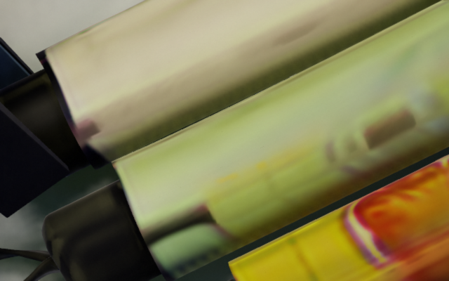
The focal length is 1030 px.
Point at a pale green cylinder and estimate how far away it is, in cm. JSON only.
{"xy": [192, 217], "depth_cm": 36.7}
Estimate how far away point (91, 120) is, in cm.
38.9
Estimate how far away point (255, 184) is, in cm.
36.8
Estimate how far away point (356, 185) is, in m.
0.383
